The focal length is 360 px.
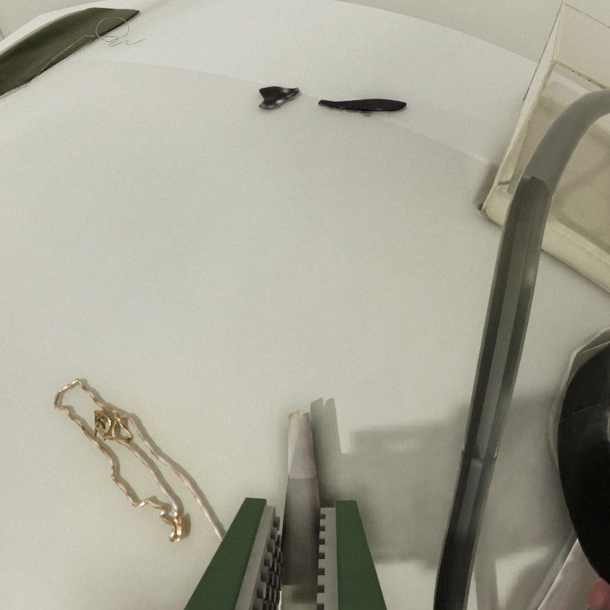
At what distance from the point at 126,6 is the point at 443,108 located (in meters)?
0.406

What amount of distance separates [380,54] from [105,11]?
351mm

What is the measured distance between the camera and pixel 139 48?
211mm

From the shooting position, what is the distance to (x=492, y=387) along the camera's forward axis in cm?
3.8

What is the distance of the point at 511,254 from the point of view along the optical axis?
1.49 inches

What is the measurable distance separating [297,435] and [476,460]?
5.2 cm

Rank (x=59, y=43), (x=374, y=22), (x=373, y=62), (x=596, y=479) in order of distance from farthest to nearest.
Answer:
(x=59, y=43) → (x=374, y=22) → (x=373, y=62) → (x=596, y=479)

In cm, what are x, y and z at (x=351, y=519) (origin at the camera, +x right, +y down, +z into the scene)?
(0.8, 4.2, 6.1)

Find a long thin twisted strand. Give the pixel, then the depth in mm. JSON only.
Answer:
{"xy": [123, 441], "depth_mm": 93}

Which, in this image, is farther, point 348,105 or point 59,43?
point 59,43

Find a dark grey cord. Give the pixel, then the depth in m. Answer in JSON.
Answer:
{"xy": [481, 439], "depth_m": 0.038}

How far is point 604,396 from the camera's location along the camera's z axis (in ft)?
0.231

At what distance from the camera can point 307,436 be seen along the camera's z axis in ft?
0.273

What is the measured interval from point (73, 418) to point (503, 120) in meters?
0.228

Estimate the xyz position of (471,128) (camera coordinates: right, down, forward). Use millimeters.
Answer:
(79, -86, 147)

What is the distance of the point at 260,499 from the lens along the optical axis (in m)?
0.069

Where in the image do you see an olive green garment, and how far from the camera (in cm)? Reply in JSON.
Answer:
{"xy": [8, 72], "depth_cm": 22.6}

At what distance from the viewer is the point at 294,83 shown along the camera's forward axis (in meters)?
0.166

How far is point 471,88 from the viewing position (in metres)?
0.164

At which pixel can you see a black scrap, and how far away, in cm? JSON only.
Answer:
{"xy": [355, 104], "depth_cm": 15.1}

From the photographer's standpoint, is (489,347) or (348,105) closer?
(489,347)
